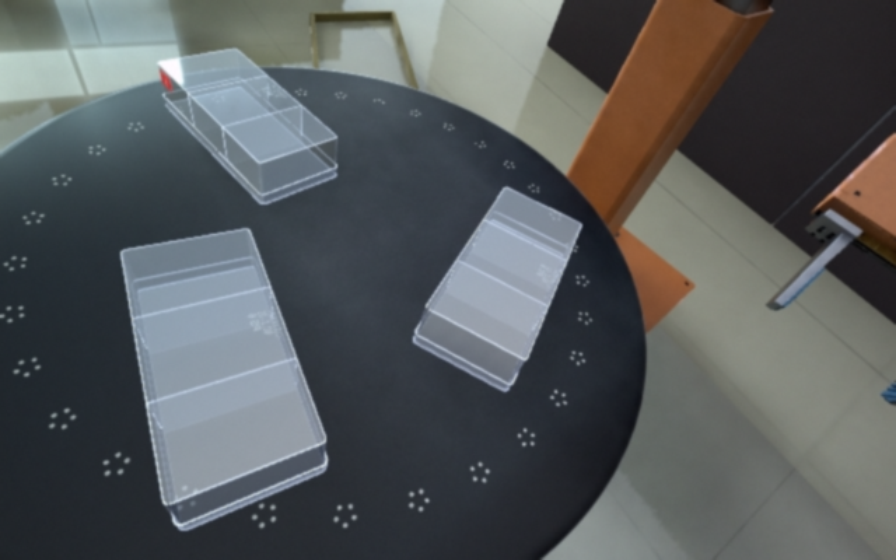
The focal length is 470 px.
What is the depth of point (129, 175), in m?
0.490
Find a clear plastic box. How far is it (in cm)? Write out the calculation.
Pixel: (514, 262)
Edge pixels: (456, 259), (548, 305)
Size in the image = sqrt((548 - 456)^2 + (305 - 259)^2) = 103 px
Actual size ≈ 9.5 cm
Depth = focal length * actual size / size in the image = 470 * 9.5 / 103 = 43.3 cm
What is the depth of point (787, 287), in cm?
36.4
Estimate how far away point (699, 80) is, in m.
0.770
